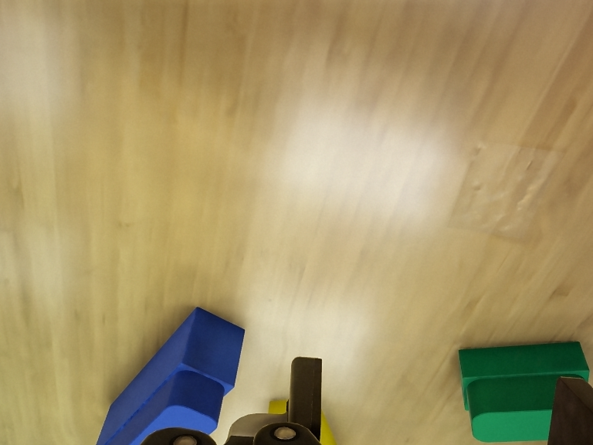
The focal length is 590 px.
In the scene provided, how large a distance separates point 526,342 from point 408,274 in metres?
0.083

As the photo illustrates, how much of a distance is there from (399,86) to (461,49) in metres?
0.026

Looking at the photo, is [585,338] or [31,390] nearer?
[585,338]

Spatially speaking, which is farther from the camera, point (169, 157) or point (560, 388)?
point (169, 157)

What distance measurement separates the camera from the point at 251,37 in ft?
0.727

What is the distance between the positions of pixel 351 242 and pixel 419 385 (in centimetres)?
12.0

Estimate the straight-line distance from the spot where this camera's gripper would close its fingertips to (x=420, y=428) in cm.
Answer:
23.8

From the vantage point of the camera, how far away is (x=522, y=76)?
0.730 feet

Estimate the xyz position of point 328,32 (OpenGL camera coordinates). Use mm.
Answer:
(12, 70, -218)

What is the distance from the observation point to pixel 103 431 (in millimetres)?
372

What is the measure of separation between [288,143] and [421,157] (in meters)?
0.056

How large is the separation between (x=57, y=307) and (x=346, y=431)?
199mm

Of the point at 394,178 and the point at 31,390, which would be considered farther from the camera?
the point at 31,390

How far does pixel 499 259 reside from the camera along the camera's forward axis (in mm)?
282

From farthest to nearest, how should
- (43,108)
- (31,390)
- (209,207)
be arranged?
(31,390)
(209,207)
(43,108)

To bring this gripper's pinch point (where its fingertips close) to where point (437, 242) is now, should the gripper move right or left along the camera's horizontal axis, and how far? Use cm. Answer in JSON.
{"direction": "right", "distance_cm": 2.9}

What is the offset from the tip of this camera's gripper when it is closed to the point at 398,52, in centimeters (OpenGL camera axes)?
(0.1, 11.1, -5.8)

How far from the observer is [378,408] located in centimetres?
37.0

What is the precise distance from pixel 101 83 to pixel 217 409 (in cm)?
16.2

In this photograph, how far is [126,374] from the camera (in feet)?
1.211

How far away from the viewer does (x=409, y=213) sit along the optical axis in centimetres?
26.9

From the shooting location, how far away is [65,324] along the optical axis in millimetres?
342

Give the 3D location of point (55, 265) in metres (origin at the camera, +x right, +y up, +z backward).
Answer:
(-0.127, -0.023, -0.311)

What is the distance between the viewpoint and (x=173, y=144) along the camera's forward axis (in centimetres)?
25.5

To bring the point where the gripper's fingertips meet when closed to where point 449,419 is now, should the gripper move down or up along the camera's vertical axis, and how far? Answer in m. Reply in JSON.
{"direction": "down", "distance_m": 0.077}

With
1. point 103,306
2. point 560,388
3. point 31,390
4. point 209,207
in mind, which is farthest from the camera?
point 31,390

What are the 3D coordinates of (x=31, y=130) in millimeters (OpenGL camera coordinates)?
(-115, 40, -257)
